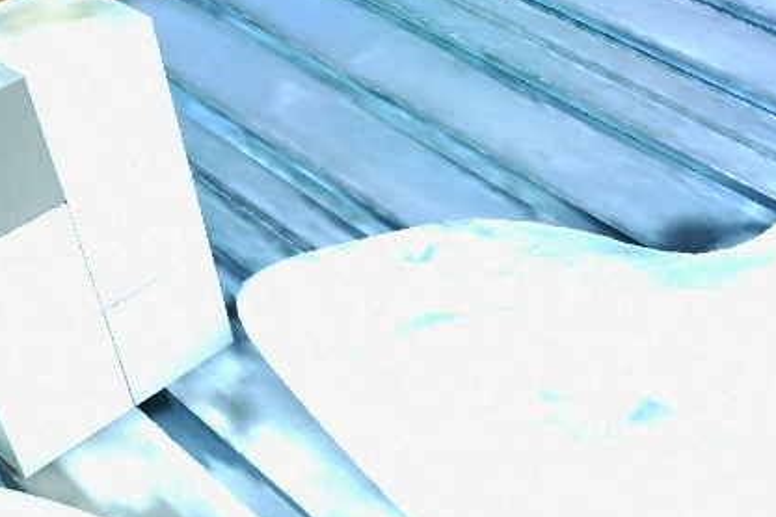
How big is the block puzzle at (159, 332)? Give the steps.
Real size ≈ 3.0 cm
Endpoints: (118, 358), (223, 295)
Size in pixels = √((223 - 118)² + (358 - 295)²) = 122 px
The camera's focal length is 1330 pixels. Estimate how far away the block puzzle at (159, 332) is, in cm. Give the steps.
Distance = focal length · real size / size in pixels = 1330 · 3.0 / 122 = 32.7 cm
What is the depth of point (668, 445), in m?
0.282
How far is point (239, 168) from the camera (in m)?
0.384
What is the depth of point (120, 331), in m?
0.298
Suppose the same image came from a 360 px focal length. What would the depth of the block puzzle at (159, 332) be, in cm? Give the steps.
Distance = focal length · real size / size in pixels = 360 · 3.0 / 122 = 8.9 cm
